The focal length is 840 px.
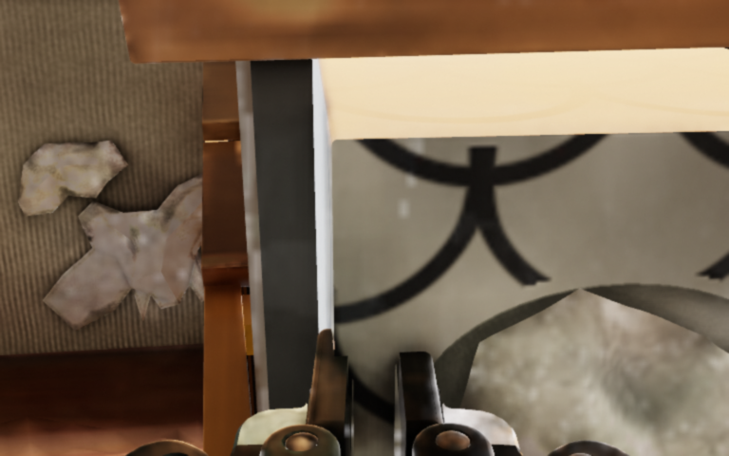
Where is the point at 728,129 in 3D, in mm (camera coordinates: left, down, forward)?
(-63, -17, 146)

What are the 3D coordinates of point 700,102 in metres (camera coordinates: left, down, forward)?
(-0.066, -0.025, 0.164)

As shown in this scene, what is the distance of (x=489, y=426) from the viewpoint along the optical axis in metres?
0.138

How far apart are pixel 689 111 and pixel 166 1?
9.7cm

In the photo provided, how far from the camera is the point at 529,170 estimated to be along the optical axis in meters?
0.145

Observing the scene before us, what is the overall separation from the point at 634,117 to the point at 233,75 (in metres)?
0.622

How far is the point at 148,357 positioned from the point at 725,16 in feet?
3.085

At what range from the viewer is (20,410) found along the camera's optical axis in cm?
101.0

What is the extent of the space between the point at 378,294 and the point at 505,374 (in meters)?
0.029

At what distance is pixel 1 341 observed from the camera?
96.2 centimetres

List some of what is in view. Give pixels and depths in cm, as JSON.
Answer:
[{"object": "larger crumpled tissue", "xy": [171, 238], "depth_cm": 88.8}, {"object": "smaller crumpled tissue", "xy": [100, 162], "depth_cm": 87.6}]

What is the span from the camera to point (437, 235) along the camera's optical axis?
0.485ft

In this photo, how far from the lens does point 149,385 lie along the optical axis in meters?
1.025

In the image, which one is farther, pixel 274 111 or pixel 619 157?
pixel 274 111

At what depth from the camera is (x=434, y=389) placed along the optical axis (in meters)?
0.144

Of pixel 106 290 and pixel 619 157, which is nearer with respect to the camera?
pixel 619 157

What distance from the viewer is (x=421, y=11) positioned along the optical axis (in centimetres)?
14.0

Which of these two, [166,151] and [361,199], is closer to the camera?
[361,199]
